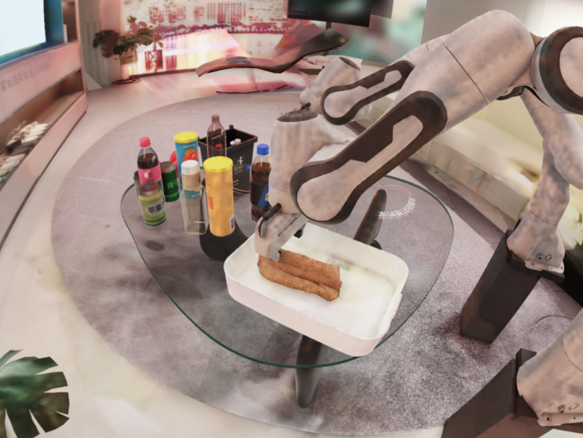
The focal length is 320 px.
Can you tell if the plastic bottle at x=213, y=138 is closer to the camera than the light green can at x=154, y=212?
No
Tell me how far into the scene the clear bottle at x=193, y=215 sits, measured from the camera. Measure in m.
0.801
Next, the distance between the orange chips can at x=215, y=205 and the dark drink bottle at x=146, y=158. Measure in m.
0.242
